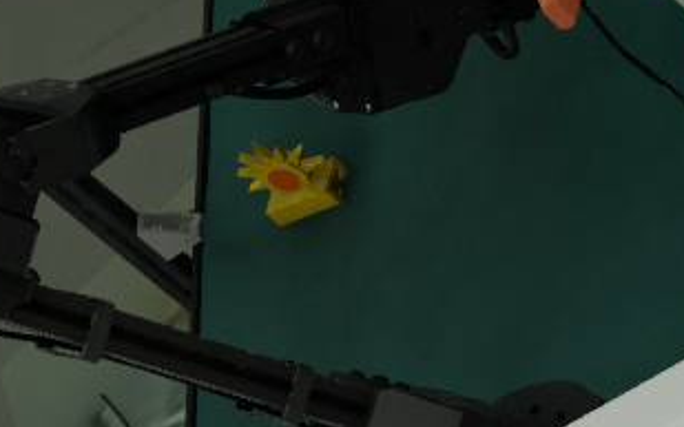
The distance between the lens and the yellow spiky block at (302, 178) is 2.7 m.
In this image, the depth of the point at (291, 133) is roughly 2.8 m.
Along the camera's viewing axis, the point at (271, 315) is 2.7 m out.
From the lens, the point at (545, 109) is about 2.6 m away.
